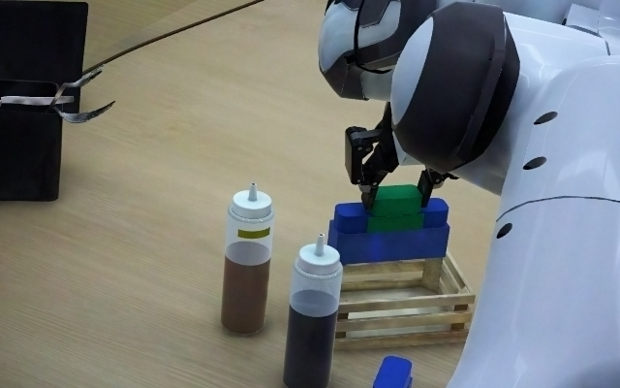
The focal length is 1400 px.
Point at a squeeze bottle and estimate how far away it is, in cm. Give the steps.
Location: (310, 348)
Opposite edges: (287, 321), (336, 327)
Span in the image = sqrt((336 - 287)**2 + (327 - 321)**2) = 49 px
Real span ~ 4.8 cm
Depth = focal length * real span / span in the image = 1400 * 4.8 / 49 = 137.1 cm
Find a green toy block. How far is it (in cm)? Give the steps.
Location: (399, 215)
Opposite edges: (371, 209), (421, 206)
Span in the image = sqrt((421 - 371)**2 + (209 - 206)**2) = 50 px
Real span ~ 5.5 cm
Depth = focal length * real span / span in the image = 1400 * 5.5 / 50 = 154.0 cm
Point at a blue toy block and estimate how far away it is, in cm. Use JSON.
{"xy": [342, 237], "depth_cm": 147.2}
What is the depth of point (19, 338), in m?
1.451
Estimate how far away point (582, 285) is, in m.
0.648
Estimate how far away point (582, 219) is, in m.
0.666
